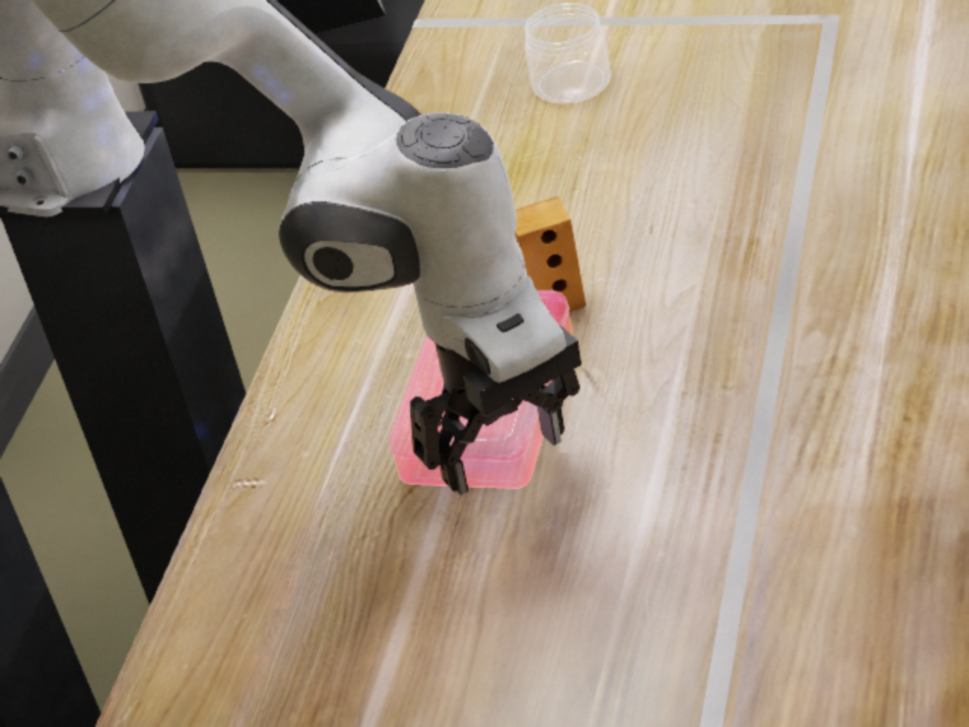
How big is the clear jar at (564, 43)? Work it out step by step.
Physical span ≈ 10.7 cm
Endpoints: (558, 4), (575, 102)
Span in the image = √((575 − 558)² + (102 − 4)²) = 99 px
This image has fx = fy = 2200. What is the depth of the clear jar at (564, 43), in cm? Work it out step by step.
Depth = focal length × physical span / span in the image = 2200 × 10.7 / 99 = 237.8 cm
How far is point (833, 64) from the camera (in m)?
2.237
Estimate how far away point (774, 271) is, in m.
2.000
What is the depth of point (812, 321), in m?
1.939
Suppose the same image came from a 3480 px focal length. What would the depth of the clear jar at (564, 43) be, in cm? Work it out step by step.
Depth = focal length × physical span / span in the image = 3480 × 10.7 / 99 = 376.1 cm
